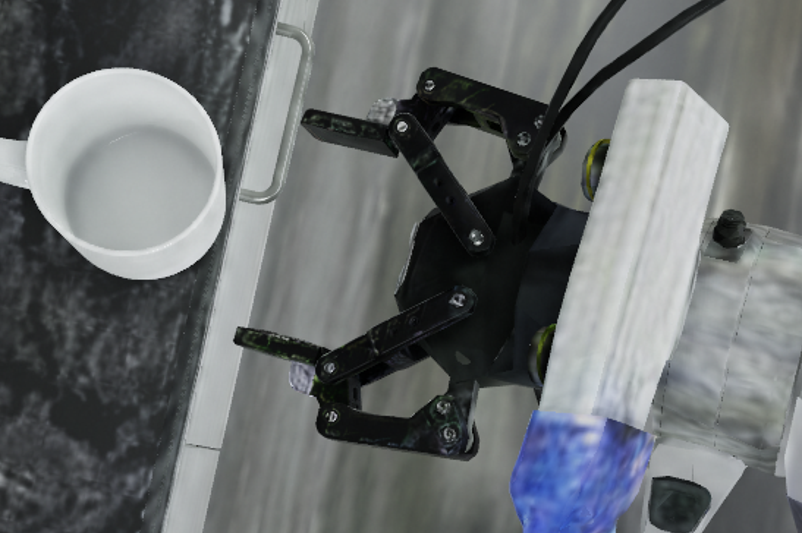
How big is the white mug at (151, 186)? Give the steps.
Actual size ~ 9.2 cm
Edge pixels: (45, 102), (215, 237)
Size in pixels = sqrt((215 - 45)**2 + (237 - 102)**2) = 217 px
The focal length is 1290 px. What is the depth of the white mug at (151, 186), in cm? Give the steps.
Distance = focal length * actual size / size in pixels = 1290 * 9.2 / 217 = 54.7 cm
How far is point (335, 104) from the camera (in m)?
1.513
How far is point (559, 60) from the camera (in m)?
1.558
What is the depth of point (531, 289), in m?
0.463
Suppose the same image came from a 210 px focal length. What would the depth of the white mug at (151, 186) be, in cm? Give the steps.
Distance = focal length * actual size / size in pixels = 210 * 9.2 / 217 = 8.9 cm
